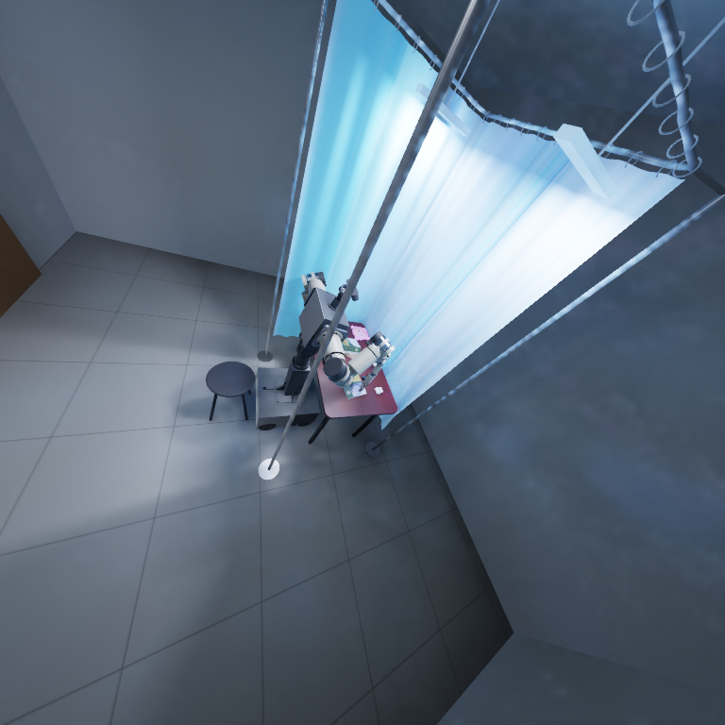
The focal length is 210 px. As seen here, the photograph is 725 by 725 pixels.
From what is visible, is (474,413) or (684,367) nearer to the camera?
(684,367)

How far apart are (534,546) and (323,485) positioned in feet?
5.748

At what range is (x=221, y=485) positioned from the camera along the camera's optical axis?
1.554m

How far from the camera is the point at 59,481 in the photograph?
1258mm

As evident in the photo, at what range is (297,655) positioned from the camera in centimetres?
123.7

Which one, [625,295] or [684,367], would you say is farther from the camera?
[625,295]

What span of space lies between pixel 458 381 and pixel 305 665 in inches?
92.12

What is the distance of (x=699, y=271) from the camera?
3.633 ft

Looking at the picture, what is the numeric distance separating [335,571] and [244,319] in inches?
102.96

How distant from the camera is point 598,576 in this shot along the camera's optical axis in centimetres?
137.1

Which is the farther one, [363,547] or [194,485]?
[363,547]

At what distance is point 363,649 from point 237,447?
159.4cm

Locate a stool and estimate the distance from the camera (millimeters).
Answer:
[239, 384], 1598 millimeters

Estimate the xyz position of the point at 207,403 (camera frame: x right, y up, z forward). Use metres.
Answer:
(-1.358, -0.359, 1.847)

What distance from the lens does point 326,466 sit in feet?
6.373

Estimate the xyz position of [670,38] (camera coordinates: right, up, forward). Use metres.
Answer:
(0.557, 0.586, 0.382)

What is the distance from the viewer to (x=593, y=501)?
4.609 ft

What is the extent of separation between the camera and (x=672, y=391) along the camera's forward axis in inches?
45.81
